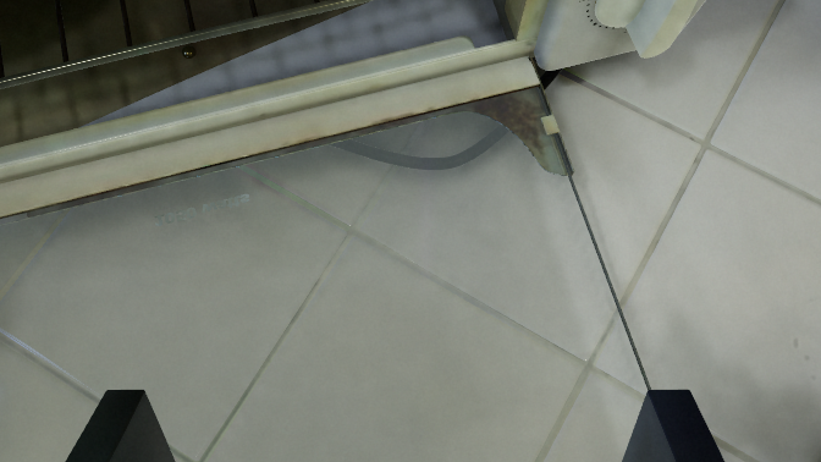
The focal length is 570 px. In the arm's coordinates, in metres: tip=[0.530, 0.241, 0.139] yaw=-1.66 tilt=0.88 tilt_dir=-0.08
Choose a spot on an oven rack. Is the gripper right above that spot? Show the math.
Oven rack: pixel (233, 28)
Where the gripper would land: (410, 384)
Offset right in the picture ≈ -0.056 m
Offset up in the picture ≈ 0.109 m
Picture right, in the arm's axes = (cos(yaw), sin(yaw)) = (cos(-1.66), sin(-1.66)) = (-0.089, -0.996)
Picture up, in the arm's axes = (-sin(yaw), cos(yaw)) = (0.996, -0.089)
Move = offset right · picture right + offset up · picture up = -0.056 · (-0.089, -0.996) + 0.109 · (0.996, -0.089) = (0.114, 0.046) m
Goal = tip + move = (0.530, 0.241) + (0.114, 0.046) = (0.644, 0.287) m
Distance to move = √(0.114² + 0.046²) = 0.123 m
Lined up (within 0.02 m)? 0.123 ≥ 0.02, so no
